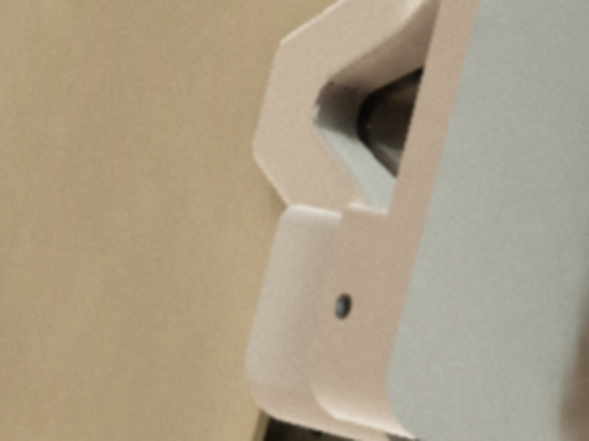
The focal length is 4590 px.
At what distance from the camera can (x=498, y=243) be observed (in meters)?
0.410

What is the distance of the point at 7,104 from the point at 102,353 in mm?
42

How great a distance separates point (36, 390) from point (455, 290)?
0.147 metres

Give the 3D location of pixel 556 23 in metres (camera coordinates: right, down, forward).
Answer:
(0.024, -0.018, 0.411)

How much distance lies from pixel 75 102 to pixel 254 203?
43 millimetres

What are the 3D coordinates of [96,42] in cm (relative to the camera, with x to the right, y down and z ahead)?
(-2.4, -2.2, 55.4)

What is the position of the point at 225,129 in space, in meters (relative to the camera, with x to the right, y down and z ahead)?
(-0.008, -0.011, 0.529)

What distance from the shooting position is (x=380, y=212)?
0.412m

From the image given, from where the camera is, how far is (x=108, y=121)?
549 mm

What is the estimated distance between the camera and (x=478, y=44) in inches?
16.01

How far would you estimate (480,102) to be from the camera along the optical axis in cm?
40.8

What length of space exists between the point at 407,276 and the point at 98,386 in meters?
0.137

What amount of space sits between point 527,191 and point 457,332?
0.047ft

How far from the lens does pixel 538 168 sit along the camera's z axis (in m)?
0.412

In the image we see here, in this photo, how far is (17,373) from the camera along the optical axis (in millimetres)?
551

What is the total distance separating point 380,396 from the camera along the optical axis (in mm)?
407

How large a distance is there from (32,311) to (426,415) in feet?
0.494

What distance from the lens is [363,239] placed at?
41.3 centimetres
